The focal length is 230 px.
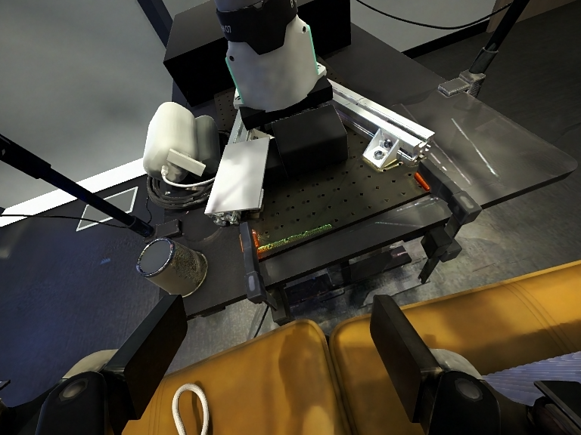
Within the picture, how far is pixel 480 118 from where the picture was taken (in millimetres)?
375

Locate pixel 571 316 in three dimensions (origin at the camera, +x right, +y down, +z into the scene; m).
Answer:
(0.290, 0.102, 0.238)

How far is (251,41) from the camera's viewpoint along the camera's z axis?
1.083 ft

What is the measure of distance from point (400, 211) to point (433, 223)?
43 millimetres

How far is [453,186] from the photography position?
27.2 centimetres

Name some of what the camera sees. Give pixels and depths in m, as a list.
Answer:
- grey cup [191, 266]: 0.316 m
- tangled white cord [202, 396]: 0.270 m

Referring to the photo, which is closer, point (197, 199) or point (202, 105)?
point (197, 199)

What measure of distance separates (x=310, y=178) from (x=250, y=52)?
0.21 m

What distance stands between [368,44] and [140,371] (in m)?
0.77

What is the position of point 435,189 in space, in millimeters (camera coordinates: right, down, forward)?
(189, -37, 300)

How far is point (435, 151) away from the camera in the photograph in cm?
36.1

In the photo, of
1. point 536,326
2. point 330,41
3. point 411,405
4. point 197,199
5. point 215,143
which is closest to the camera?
point 411,405

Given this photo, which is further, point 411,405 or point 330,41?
point 330,41

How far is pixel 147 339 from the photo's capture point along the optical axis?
0.08m

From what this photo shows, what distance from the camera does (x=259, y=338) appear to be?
11.69 inches

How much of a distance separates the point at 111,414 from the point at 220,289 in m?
0.27

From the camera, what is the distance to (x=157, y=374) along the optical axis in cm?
8.2

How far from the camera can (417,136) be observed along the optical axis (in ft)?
1.09
